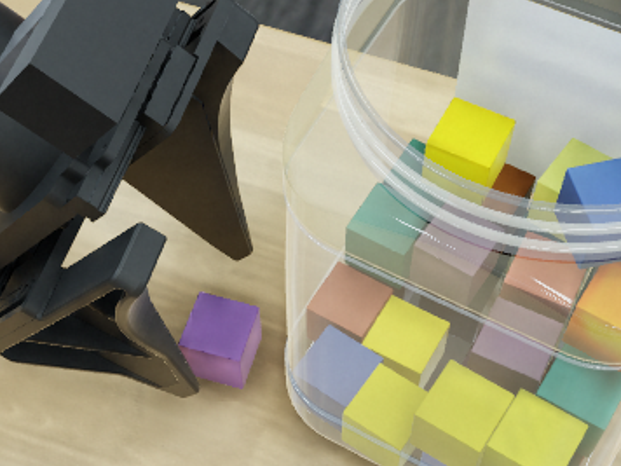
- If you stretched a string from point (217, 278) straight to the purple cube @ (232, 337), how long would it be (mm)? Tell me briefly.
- The 3D distance between point (217, 278) and the purple cube @ (232, 337) comes to 51 millimetres.
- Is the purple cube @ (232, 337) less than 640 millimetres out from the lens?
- Yep.
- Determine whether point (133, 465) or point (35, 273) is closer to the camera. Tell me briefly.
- Of point (133, 465) and point (35, 273), the shallower in depth is point (35, 273).
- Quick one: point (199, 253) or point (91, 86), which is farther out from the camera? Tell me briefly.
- Ranking point (91, 86) and point (199, 253) by depth, the farther comes out as point (199, 253).
